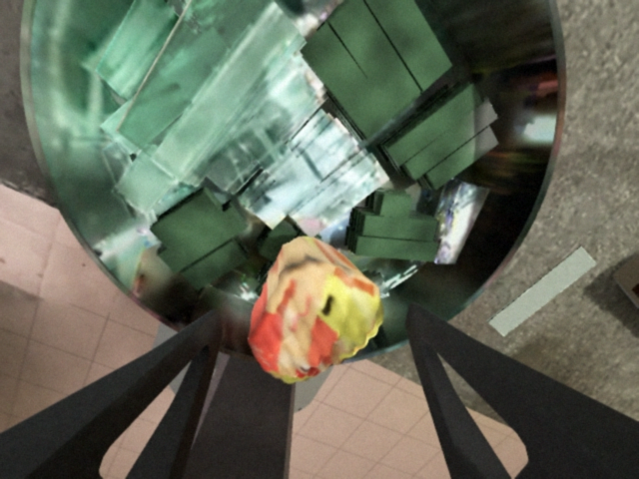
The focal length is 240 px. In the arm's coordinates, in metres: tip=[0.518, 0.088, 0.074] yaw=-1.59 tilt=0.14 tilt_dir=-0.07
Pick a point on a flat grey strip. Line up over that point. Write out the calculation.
Flat grey strip: at (546, 285)
Going straight down, the gripper lands at: (313, 277)
Offset right in the picture ~ 0.203 m
Offset up in the picture ~ -0.037 m
Picture right, in the arm's axes = (cos(yaw), sin(yaw)) = (cos(-1.59), sin(-1.59)) = (-0.019, -1.000)
Picture up, in the arm's axes = (-sin(yaw), cos(yaw)) = (1.000, -0.019)
Move = offset right * picture right + offset up * picture up = 0.203 * (-0.019, -1.000) + (-0.037) * (1.000, -0.019) = (-0.041, -0.202) m
Goal = tip + move = (0.518, 0.088) + (-0.041, -0.202) = (0.477, -0.114) m
Length of the move = sqrt((-0.041)**2 + (-0.202)**2) = 0.206 m
Already lined up (within 0.02 m)? 0.206 >= 0.02, so no
